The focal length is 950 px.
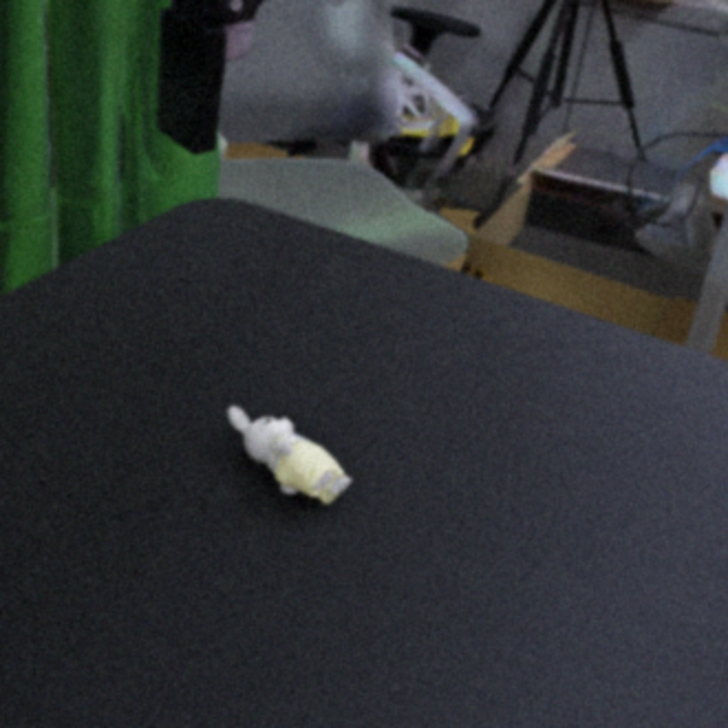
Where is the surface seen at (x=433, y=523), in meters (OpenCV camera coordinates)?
(0.044, 0.099, 0.613)

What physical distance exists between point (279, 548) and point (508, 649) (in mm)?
143

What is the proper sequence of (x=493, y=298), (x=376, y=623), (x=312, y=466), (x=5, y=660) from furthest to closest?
(x=493, y=298), (x=312, y=466), (x=376, y=623), (x=5, y=660)

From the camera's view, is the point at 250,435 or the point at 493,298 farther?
the point at 493,298

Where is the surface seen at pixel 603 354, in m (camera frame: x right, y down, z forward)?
(0.204, -0.010, 0.814)

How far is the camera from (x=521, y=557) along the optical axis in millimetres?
599

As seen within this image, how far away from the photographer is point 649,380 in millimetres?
788

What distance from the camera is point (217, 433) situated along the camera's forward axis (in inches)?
26.04

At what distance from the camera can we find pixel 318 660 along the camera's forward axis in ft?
1.695

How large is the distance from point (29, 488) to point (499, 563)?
289mm

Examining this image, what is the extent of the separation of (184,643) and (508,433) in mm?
289

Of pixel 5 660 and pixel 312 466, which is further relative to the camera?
pixel 312 466

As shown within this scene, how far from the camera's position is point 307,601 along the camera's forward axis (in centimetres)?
54.9

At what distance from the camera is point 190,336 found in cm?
75.8

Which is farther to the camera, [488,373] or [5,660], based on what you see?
[488,373]

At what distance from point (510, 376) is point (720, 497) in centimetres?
18.1

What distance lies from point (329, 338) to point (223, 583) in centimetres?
27.4

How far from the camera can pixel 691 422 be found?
0.744 m

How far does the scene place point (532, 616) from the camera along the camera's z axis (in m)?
0.560

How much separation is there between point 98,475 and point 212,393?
11.4 cm

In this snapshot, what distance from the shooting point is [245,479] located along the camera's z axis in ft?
2.053

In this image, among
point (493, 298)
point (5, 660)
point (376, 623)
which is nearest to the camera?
point (5, 660)

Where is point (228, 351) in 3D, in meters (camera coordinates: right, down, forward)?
(-0.105, -0.011, 0.746)
